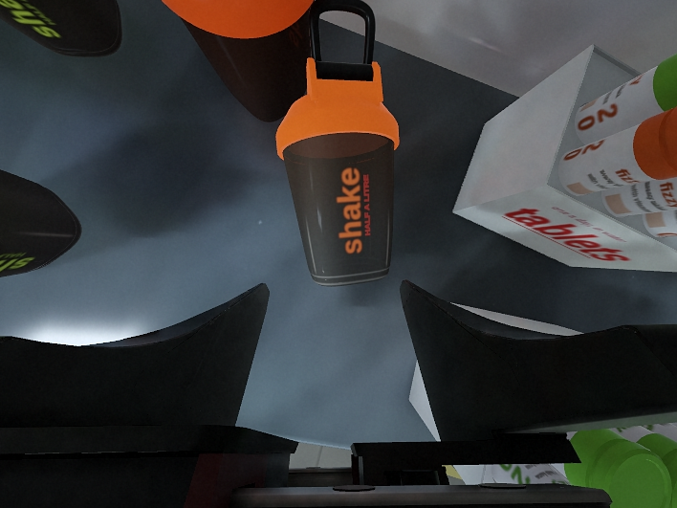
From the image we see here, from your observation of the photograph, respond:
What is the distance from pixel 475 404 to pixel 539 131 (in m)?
0.181

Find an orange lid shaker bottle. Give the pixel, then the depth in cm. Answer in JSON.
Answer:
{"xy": [343, 240], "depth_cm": 14.4}

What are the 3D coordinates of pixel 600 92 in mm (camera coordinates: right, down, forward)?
(167, -104, 141)

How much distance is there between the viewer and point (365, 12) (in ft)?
0.397

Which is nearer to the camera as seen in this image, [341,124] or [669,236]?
[341,124]

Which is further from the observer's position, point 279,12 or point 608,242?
point 608,242

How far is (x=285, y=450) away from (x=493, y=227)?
9.60 inches

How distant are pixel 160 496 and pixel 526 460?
84 millimetres

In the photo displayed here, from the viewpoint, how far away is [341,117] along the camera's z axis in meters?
0.123

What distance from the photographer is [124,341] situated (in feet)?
0.225

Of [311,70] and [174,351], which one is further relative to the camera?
[311,70]

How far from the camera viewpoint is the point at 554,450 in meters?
0.063

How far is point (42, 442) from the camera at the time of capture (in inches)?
1.07

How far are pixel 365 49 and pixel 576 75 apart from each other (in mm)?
137

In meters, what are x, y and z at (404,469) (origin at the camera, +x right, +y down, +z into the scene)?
(0.018, 0.057, 0.062)

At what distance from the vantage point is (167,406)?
6.9cm

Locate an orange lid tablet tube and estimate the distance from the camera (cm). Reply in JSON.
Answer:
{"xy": [608, 159], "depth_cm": 11.5}

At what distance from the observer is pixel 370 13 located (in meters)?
0.121

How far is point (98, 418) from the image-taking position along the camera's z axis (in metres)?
0.050
